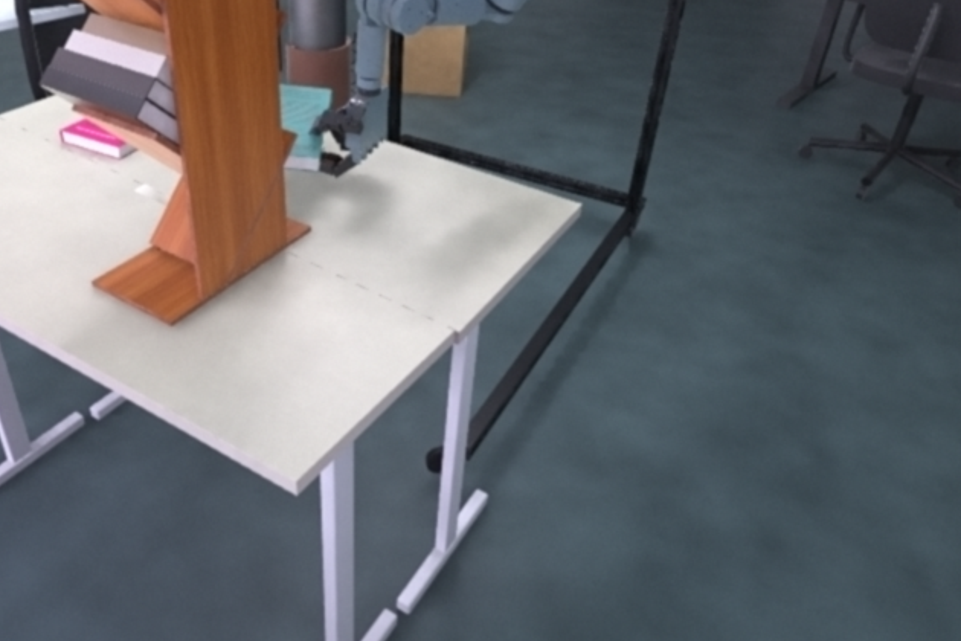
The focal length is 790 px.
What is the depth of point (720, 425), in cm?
206.1
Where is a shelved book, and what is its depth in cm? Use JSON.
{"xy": [64, 86], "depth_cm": 98.3}
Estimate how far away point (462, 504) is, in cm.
183.0
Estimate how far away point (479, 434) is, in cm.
181.6
